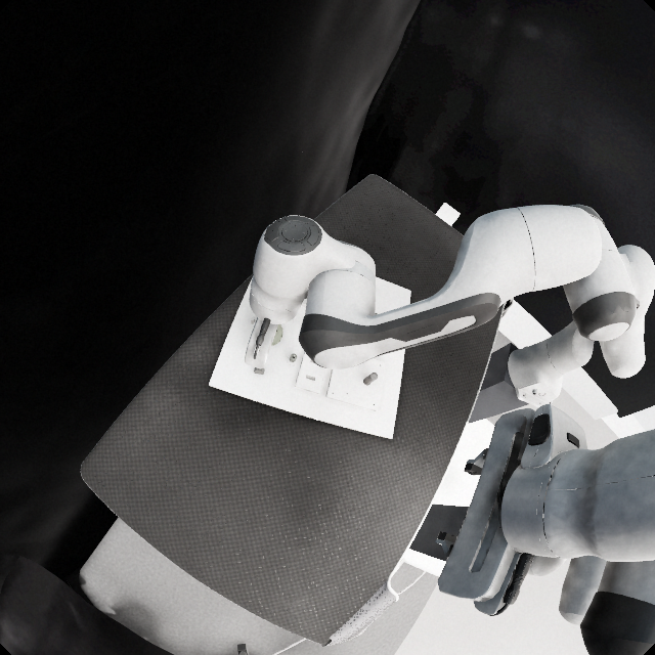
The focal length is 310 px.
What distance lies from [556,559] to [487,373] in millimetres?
611

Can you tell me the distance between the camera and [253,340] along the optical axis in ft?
1.59

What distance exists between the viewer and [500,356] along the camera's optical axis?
854 mm

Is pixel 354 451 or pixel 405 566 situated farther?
pixel 405 566

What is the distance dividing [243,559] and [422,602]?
51.75 inches

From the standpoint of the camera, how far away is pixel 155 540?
411 mm

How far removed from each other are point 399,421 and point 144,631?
148.1 cm

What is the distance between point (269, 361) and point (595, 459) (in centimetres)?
55.8

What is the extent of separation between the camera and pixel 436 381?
27.89 inches

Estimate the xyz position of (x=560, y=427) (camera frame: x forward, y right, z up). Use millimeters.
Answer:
(205, 197, -85)

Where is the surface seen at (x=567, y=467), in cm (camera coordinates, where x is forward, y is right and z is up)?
(15.8, 16.7, -9.7)

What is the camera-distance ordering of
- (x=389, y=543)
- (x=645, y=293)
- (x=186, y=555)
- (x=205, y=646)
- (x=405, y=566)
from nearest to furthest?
(x=645, y=293) → (x=186, y=555) → (x=389, y=543) → (x=205, y=646) → (x=405, y=566)

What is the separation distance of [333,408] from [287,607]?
16.39 inches

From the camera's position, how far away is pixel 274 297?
43.2cm

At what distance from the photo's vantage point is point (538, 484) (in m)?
0.17

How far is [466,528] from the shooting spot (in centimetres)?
24.0

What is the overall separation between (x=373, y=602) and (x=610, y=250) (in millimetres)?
735

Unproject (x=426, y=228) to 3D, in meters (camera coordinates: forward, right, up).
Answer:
(0.943, 0.318, 0.318)

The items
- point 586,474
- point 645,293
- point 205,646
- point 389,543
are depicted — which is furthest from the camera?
point 205,646

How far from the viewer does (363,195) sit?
92.7 centimetres

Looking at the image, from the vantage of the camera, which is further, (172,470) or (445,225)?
(445,225)

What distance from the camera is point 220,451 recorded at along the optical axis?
521mm

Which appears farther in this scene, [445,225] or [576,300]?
[445,225]
